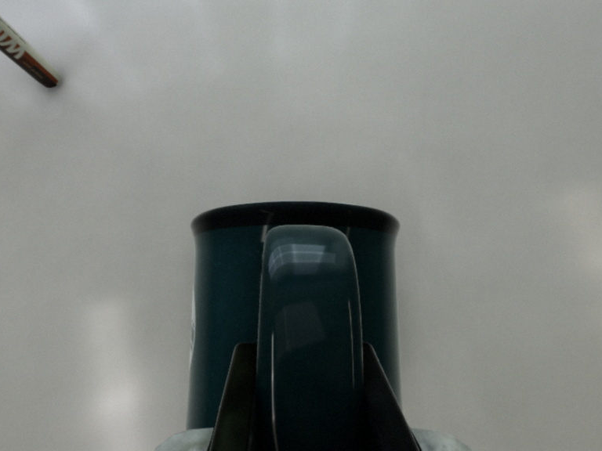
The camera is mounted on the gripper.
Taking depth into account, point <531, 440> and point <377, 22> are 12.8 inches apart.
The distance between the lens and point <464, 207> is 8.7 inches.
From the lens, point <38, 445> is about 6.6 inches away.
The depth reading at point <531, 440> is 7.4 inches.
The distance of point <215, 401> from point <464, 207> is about 8.1 inches.
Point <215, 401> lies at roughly 4.0 inches from the camera.
